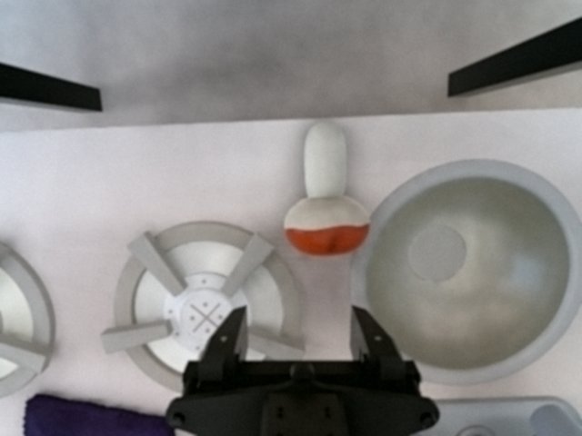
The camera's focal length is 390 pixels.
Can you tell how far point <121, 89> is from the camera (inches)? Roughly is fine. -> 32
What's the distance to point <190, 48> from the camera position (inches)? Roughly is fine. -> 31
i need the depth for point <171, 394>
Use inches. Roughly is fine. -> 11
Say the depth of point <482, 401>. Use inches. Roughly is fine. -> 11
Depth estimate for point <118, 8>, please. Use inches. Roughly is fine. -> 31
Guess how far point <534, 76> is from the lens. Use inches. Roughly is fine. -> 21
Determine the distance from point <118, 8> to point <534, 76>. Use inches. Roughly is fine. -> 30
